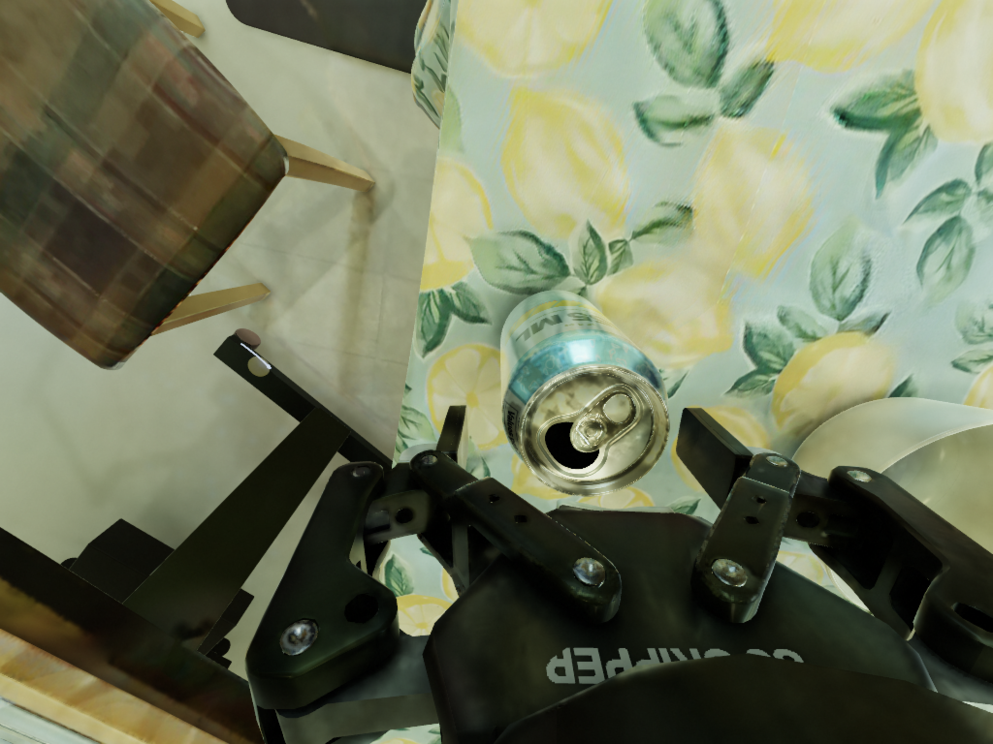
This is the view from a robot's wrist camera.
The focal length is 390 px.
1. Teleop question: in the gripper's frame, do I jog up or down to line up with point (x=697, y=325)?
Up.
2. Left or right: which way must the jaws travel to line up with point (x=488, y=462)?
Left.
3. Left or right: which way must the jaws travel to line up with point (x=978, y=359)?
Right.
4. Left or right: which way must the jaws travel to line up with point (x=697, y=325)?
Right.
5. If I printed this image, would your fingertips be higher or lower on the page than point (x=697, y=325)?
Lower.
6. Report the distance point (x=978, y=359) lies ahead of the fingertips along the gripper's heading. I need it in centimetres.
9.1 cm.
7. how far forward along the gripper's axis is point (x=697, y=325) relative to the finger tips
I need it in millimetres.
91 mm.
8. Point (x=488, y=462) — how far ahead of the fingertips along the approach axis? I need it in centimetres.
9.4 cm.
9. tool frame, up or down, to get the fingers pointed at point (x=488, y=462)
Down.
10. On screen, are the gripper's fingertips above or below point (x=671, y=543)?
Above.
